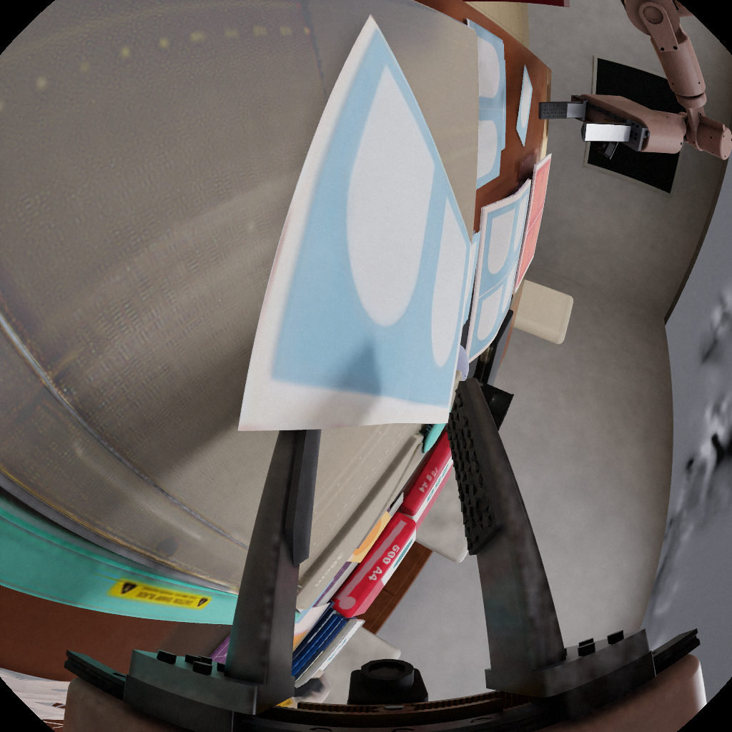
The depth of the red paper pack seen at x=397, y=547 is 58.0 cm.
Pixel x=211, y=49 and the rounded blue arch card seen at x=527, y=83 differ in depth, and the closer of them is pixel x=211, y=49.
From the camera's viewpoint, the farther of pixel x=350, y=214 and pixel x=94, y=342 is pixel x=350, y=214.
Relative to the camera, pixel x=209, y=139 sits at a depth of 6.5 cm.
Looking at pixel x=302, y=631 and pixel x=372, y=349, the one further back is pixel x=302, y=631.
The z-distance from the camera to pixel x=251, y=109 is 6.9 cm.
Taking depth into account, pixel x=94, y=342 and the red paper pack seen at x=397, y=547 are 64.5 cm apart.
